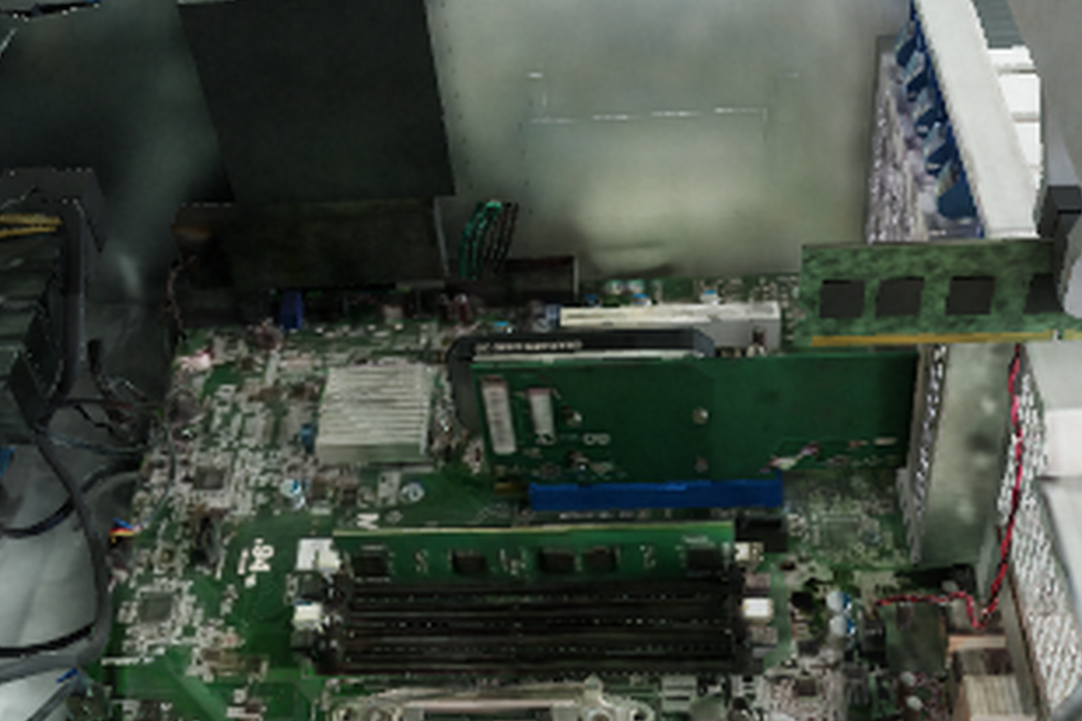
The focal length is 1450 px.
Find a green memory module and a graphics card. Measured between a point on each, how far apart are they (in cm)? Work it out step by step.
Green memory module: at (891, 306), depth ≈ 33.6 cm
Graphics card: at (772, 407), depth ≈ 48.6 cm
Offset across the image ≈ 3.5 cm
Depth offset = 48.6 - 33.6 = 15.0 cm
Total distance = √(offset across the image² + depth offset²) = √(3.5² + 15.0²) = 15.4 cm
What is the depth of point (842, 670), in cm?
45.8
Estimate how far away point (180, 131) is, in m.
0.58
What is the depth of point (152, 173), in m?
0.60
